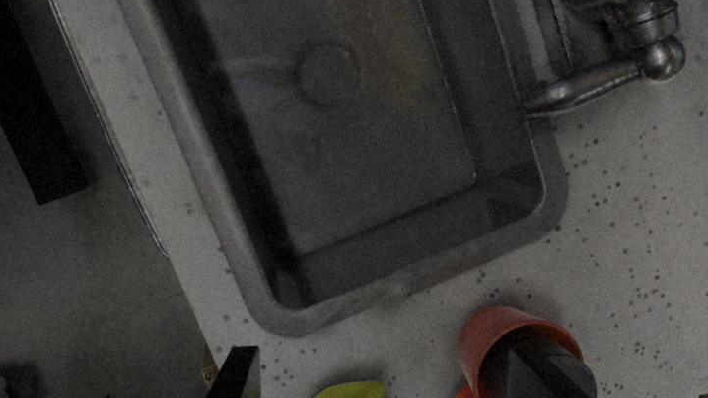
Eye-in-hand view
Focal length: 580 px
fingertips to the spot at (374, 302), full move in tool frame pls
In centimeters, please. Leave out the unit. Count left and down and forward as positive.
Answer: (-1.0, 2.6, 15.6)
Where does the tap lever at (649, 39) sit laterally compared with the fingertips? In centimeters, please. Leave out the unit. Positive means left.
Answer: -13.0
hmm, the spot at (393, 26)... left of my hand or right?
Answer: right
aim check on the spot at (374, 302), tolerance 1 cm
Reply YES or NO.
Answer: NO
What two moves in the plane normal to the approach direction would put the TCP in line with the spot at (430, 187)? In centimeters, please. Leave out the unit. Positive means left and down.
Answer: (-5.2, -3.1)
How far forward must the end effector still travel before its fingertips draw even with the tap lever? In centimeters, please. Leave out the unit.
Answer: 11.4
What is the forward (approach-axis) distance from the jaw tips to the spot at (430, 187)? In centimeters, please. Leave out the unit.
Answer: 22.6
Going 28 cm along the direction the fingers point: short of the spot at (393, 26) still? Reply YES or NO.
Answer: NO
